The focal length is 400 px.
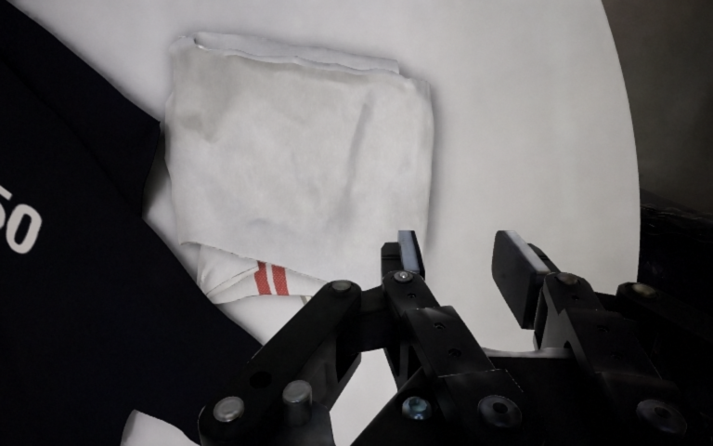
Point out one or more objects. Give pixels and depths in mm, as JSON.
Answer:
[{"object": "white folded cloth", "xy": [350, 137], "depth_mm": 250}]

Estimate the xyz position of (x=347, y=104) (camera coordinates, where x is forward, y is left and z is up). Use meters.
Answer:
(0.243, 0.005, 0.071)

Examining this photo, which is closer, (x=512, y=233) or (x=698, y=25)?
(x=512, y=233)

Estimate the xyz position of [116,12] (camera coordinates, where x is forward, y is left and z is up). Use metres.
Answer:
(0.257, 0.152, 0.134)

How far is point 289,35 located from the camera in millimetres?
242

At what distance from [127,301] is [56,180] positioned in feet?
0.348

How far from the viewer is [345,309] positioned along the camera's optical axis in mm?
106

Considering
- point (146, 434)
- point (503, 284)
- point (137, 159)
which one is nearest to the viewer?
point (503, 284)

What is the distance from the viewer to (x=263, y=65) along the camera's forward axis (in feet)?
0.798

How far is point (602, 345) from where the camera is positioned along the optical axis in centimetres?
8.5

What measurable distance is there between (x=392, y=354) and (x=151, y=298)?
269 millimetres

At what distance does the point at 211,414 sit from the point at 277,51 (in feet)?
0.710

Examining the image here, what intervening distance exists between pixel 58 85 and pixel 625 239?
38.4cm

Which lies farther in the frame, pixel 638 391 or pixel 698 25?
pixel 698 25

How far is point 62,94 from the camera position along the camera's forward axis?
0.278 m

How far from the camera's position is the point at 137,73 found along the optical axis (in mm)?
269

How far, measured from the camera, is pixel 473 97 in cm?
23.5

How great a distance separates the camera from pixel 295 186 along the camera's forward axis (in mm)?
268
